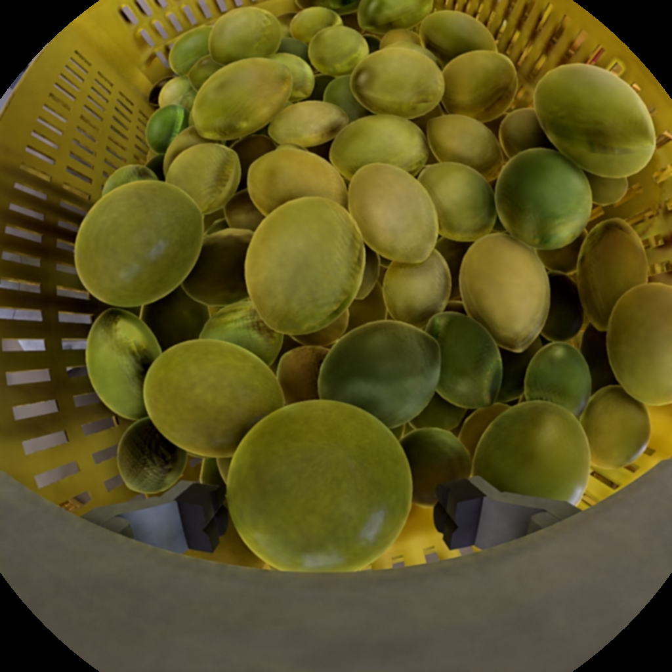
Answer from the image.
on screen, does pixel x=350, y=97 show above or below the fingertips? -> Pixel x=350, y=97 appears above the fingertips in the image.
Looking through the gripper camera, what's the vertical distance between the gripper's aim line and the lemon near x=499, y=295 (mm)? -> Go 76 millimetres up.
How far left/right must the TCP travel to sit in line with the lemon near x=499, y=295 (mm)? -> 74 millimetres right, approximately.
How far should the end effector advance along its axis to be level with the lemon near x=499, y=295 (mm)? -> Something like 24 millimetres.
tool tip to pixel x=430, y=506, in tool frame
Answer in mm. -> 44 millimetres right, 17 millimetres down and 24 millimetres forward in the gripper frame.
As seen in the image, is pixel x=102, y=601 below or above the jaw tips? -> Pixel x=102, y=601 appears below the jaw tips in the image.
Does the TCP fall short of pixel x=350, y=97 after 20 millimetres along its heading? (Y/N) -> Y.
